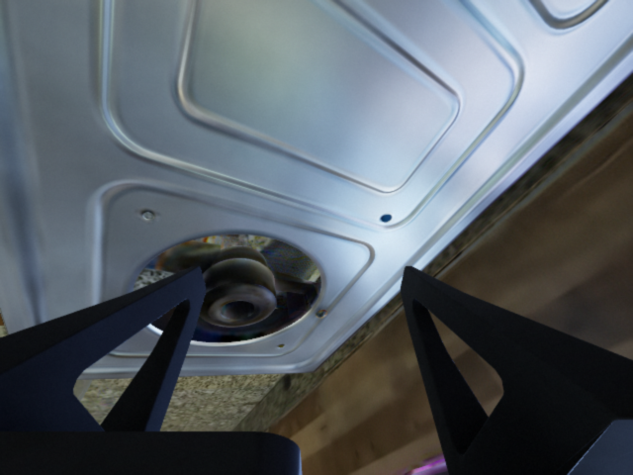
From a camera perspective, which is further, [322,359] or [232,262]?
[322,359]

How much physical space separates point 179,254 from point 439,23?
0.23 meters

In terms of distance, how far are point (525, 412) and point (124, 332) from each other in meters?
0.10

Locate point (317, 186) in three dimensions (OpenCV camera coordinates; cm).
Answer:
(0.1, -3.4, 17.0)

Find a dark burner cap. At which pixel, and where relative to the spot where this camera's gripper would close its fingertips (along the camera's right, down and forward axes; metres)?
(230, 292), offset (-0.063, 0.026, 0.093)

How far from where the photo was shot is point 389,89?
5.41 inches

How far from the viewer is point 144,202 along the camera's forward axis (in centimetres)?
15.2

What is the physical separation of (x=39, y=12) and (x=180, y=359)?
0.445 feet

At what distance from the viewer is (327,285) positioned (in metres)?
0.25

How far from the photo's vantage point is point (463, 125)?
0.16 m

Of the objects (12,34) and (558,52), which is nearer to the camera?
(12,34)

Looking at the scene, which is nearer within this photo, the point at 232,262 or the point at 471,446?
the point at 471,446

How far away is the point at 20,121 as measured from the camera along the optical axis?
0.11 m

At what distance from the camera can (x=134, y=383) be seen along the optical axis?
87 mm

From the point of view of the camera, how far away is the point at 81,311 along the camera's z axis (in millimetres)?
68

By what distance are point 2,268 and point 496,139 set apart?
32.0 cm

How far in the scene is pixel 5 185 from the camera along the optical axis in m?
0.12

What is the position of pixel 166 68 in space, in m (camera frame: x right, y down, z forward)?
(-0.065, -0.073, 0.113)
